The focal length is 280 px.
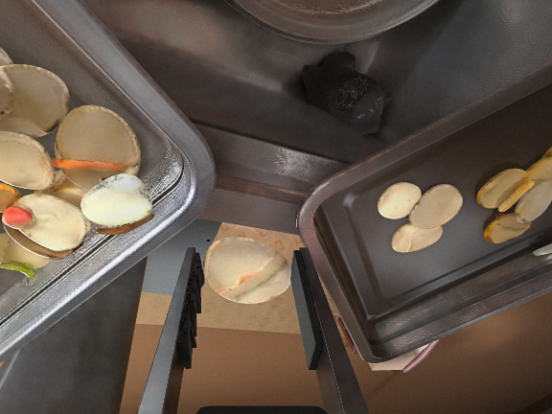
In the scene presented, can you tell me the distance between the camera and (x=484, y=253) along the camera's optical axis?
1.046 ft

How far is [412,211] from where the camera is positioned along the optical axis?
251 millimetres

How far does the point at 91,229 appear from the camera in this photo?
17.9 cm

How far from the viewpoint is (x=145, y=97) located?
11.3 centimetres

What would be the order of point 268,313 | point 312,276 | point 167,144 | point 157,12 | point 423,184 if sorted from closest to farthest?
1. point 312,276
2. point 167,144
3. point 423,184
4. point 157,12
5. point 268,313

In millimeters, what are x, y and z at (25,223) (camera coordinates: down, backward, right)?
(11, -158, -160)

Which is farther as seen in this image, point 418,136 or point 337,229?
point 337,229

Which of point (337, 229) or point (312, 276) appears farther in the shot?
point (337, 229)

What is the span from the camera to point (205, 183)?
143 millimetres

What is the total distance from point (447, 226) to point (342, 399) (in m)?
0.242

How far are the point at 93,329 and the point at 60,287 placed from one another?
0.917 ft

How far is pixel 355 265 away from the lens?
0.917ft

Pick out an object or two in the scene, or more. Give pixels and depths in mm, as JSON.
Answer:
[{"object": "dark rag", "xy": [333, 74], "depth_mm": 411}]

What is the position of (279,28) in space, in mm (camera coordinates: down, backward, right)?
(-180, -283, 1)

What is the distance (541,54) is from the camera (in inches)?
9.90

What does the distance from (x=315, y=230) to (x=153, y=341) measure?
1.891m

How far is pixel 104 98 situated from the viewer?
0.146 meters
